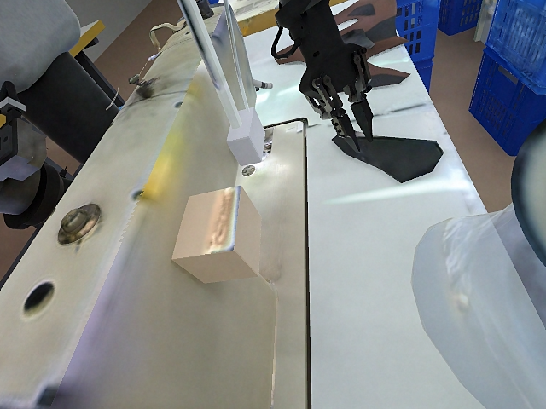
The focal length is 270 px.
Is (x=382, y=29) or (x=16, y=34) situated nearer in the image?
(x=16, y=34)

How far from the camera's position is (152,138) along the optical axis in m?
0.200

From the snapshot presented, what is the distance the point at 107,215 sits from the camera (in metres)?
0.162

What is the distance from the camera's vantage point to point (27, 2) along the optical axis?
14.98 inches

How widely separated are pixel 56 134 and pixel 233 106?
0.389 meters

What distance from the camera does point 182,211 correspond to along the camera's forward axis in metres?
0.192

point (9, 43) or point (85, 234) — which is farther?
point (9, 43)

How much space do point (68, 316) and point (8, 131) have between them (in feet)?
0.646

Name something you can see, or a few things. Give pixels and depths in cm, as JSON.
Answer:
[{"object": "blue crate", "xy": [509, 54], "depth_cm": 103.2}]

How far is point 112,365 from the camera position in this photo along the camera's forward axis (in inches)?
4.94

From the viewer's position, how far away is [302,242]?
37.1 cm

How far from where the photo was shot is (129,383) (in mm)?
132

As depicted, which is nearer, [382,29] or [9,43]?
[9,43]

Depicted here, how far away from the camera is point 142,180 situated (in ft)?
0.573

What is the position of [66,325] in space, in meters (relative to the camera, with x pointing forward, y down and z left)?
(0.124, 0.056, 0.094)

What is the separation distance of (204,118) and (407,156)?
0.299m

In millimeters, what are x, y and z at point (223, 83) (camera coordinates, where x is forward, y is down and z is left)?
(249, -111, 46)

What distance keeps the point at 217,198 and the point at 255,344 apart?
0.161 metres
